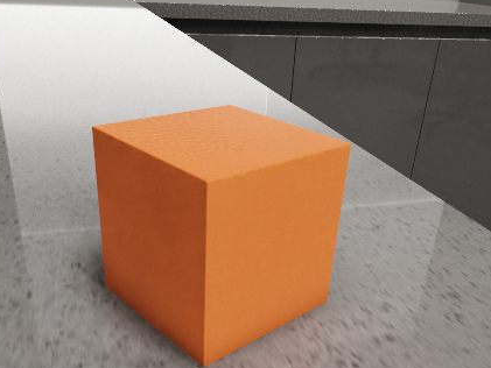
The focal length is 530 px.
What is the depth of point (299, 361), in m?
0.17
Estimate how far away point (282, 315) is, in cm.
17.9
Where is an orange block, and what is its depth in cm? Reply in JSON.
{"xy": [212, 235], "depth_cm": 14.1}
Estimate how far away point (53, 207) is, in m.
0.26
